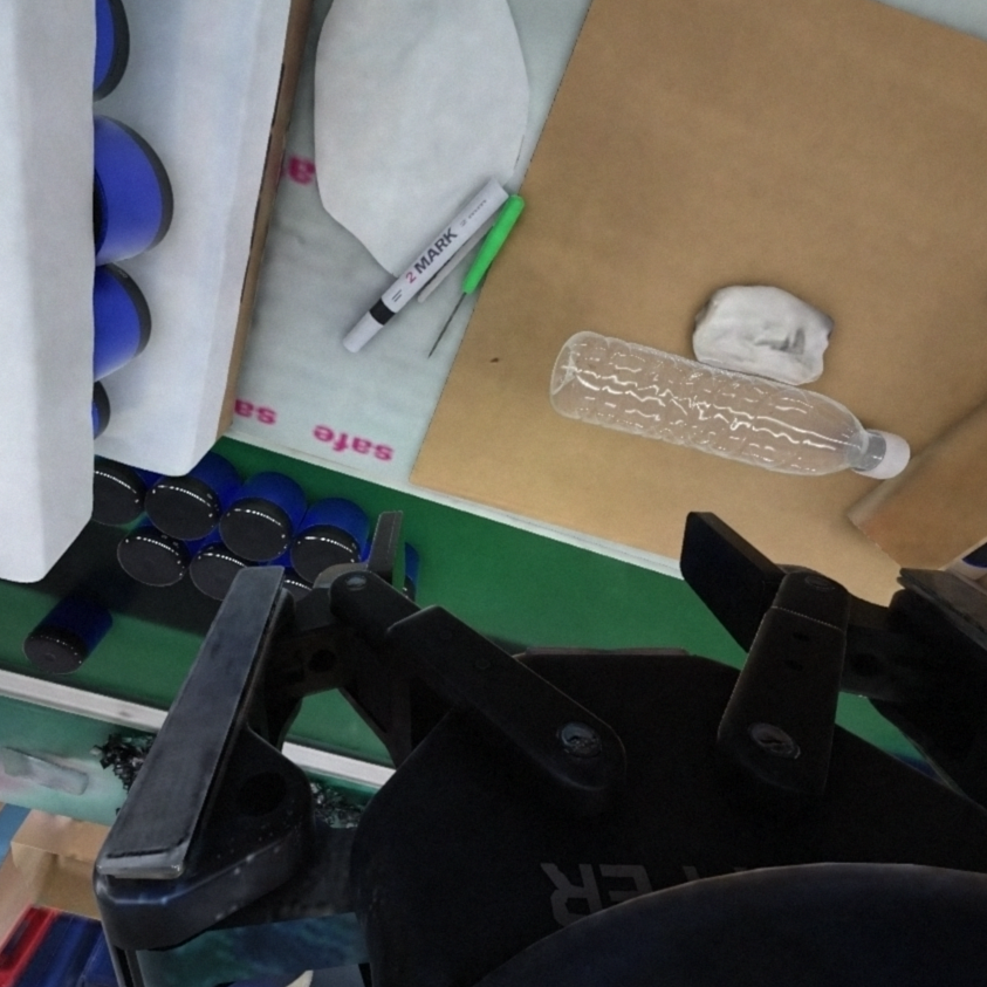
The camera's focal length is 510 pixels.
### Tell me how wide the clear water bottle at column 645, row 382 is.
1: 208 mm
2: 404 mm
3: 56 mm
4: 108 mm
3

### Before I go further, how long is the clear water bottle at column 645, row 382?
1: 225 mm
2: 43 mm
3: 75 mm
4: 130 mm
1

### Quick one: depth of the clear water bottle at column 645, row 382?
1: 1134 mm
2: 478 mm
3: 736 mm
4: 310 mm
4

